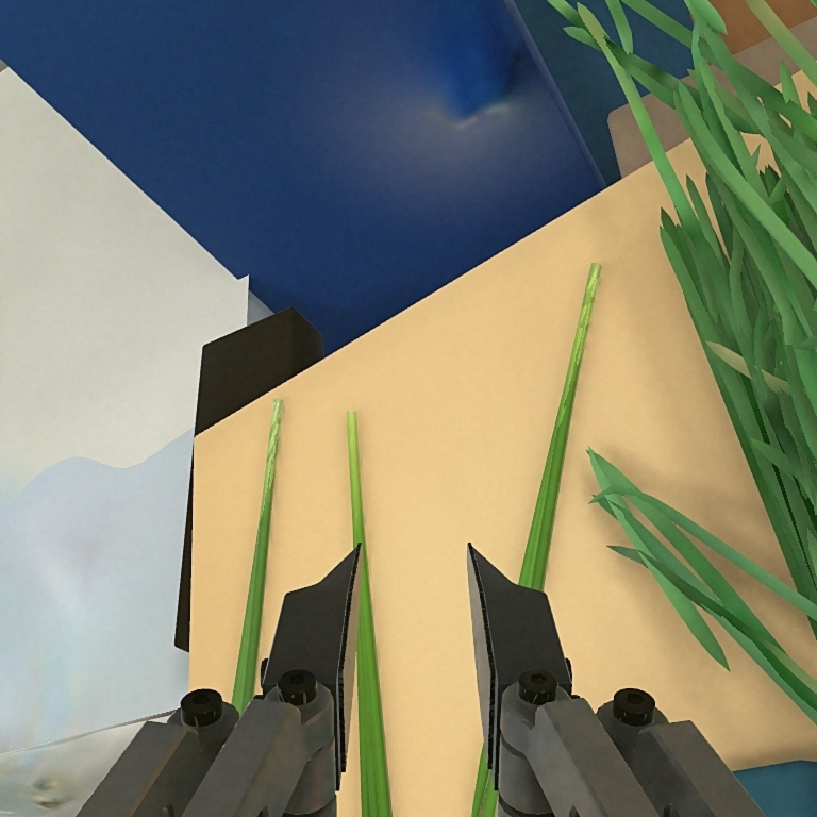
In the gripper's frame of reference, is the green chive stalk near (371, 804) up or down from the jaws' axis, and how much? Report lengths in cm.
13.1 down
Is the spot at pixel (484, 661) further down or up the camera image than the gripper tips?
down
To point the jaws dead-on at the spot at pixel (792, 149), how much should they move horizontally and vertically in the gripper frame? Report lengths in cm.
11.7 right; 7.7 up
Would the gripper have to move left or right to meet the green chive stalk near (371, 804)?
left
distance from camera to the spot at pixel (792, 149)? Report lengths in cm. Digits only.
28.2
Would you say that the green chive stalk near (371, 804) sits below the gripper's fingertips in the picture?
yes
